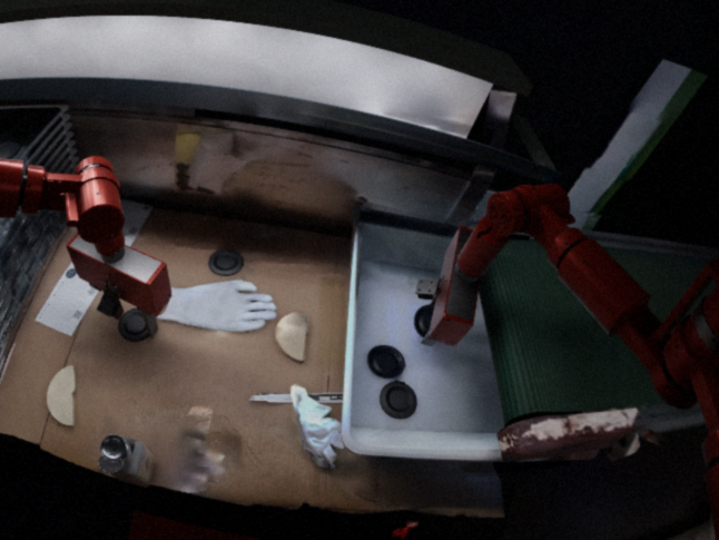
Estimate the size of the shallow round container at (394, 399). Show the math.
True size ≈ 6.6 cm
Edge pixels: (384, 386), (412, 414)
Size in pixels = √((412 − 384)² + (414 − 386)²) = 40 px
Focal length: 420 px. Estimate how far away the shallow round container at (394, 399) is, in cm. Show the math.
Distance = focal length × true size / size in pixels = 420 × 6.6 / 40 = 69.3 cm
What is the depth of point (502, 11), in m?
0.51
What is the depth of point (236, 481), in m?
0.55
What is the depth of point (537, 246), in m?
0.70
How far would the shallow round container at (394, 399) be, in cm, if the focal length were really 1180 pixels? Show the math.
Distance = focal length × true size / size in pixels = 1180 × 6.6 / 40 = 194.7 cm
